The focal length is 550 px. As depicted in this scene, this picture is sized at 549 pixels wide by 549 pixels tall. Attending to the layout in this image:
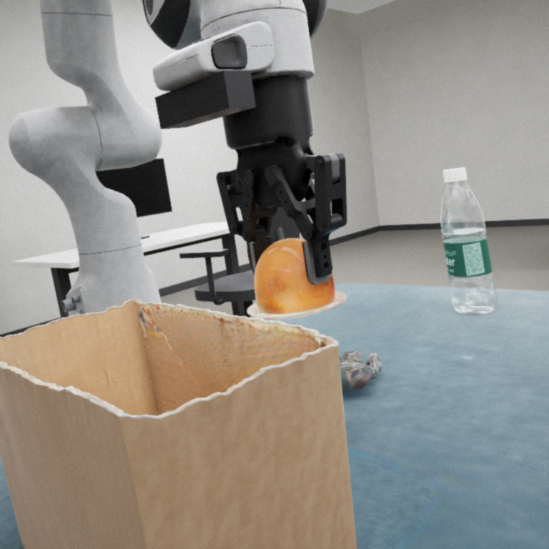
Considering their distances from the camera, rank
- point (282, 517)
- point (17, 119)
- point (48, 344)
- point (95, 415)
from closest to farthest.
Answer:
1. point (95, 415)
2. point (282, 517)
3. point (48, 344)
4. point (17, 119)

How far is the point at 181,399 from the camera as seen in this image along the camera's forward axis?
0.440 m

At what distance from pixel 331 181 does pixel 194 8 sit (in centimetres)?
18.8

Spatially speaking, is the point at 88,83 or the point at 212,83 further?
the point at 88,83

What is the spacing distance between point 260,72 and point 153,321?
21.5 centimetres

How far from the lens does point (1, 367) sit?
0.319 m

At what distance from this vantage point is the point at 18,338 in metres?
0.402

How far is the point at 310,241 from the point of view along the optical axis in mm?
450

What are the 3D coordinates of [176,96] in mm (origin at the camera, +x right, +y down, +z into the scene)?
(-75, -136, 419)

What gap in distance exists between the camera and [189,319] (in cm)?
41.1

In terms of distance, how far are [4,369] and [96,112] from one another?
690 millimetres

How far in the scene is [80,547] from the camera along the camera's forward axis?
0.985ft

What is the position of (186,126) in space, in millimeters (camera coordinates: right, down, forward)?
(-73, -122, 451)

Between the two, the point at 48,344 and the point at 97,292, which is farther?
the point at 97,292

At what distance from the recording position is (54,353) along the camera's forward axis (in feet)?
1.377

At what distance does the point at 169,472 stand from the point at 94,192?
753 mm

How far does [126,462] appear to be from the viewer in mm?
226
